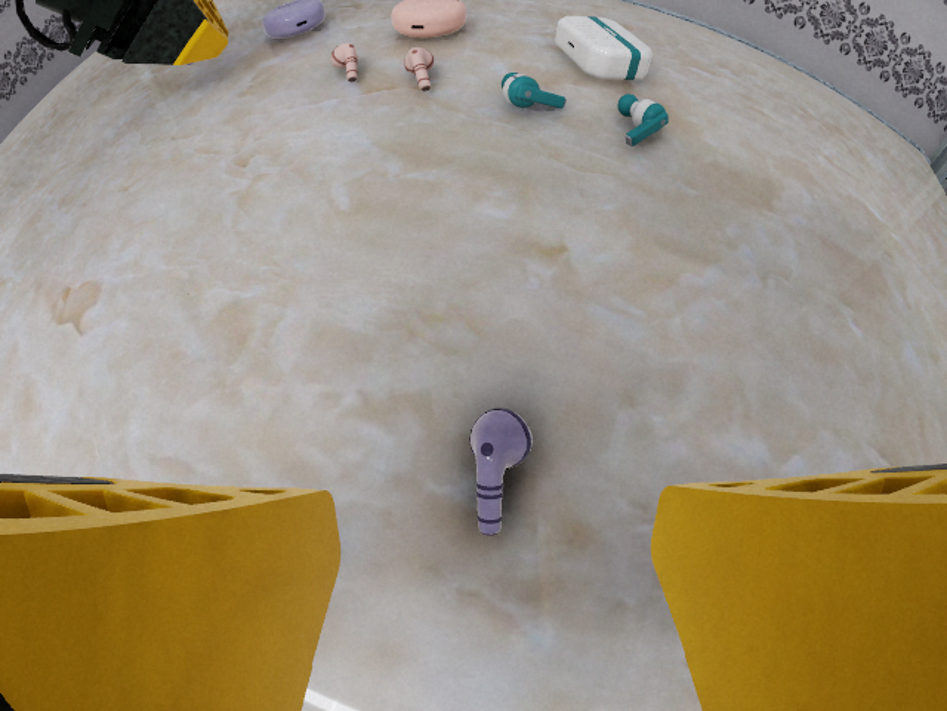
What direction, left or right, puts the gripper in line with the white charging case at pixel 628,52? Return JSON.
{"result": "right"}
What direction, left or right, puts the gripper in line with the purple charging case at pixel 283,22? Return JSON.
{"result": "left"}
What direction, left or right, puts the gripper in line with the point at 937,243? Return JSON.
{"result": "right"}
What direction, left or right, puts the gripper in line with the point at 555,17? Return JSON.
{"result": "right"}
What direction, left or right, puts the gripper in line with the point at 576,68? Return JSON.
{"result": "right"}
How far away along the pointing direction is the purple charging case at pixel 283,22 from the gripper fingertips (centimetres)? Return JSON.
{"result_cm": 19.4}
